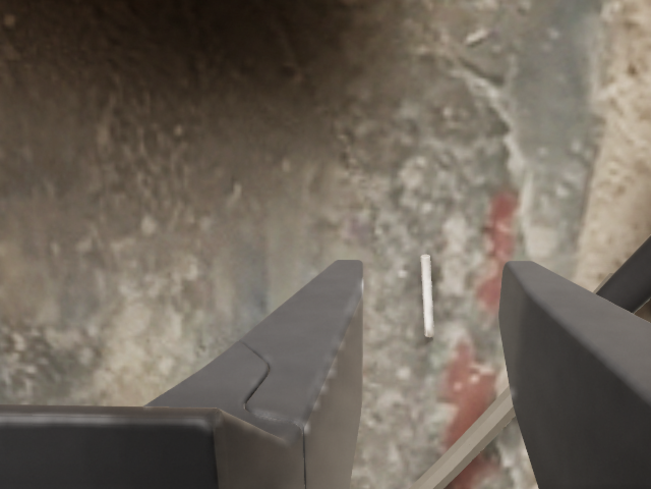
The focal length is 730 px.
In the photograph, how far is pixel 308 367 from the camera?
70mm

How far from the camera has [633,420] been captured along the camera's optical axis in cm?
6.6

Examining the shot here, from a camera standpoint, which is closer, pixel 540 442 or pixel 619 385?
pixel 619 385

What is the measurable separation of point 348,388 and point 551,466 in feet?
0.085

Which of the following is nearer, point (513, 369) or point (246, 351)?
point (246, 351)

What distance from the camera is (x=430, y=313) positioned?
0.720 ft

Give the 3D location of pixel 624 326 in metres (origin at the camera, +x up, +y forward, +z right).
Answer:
(-0.009, 0.079, 0.032)

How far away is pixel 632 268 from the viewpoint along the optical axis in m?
0.200

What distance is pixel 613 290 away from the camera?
20.2cm

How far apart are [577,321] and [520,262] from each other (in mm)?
24

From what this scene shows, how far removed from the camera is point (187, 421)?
36 millimetres

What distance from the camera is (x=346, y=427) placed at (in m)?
0.086

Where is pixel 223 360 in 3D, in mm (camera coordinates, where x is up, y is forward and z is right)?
(-11, 72, -10)

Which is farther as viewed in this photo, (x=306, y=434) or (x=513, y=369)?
(x=513, y=369)

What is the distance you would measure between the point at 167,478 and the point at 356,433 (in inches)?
2.43

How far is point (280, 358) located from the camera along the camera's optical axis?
0.072 meters

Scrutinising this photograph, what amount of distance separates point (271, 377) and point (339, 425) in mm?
15
